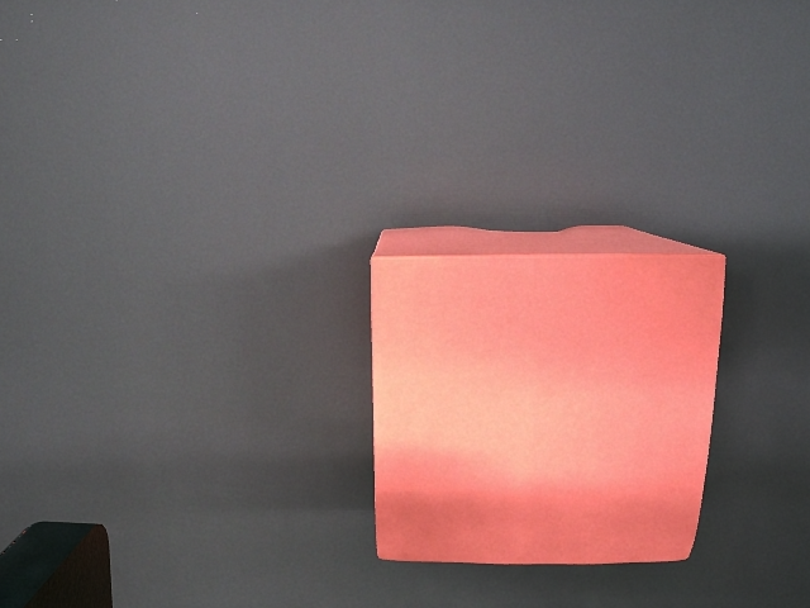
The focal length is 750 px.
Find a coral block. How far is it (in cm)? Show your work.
Pixel: (547, 360)
Endpoints: (373, 395), (715, 395)
Size in pixels = 715 − 373 = 342 px
True size ≈ 6.5 cm
Distance from the camera = focal length × true size ÷ size in pixels = 750 × 6.5 ÷ 342 = 14.3 cm
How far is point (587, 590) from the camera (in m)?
0.21
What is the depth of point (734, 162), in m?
0.19
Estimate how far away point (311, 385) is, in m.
0.20
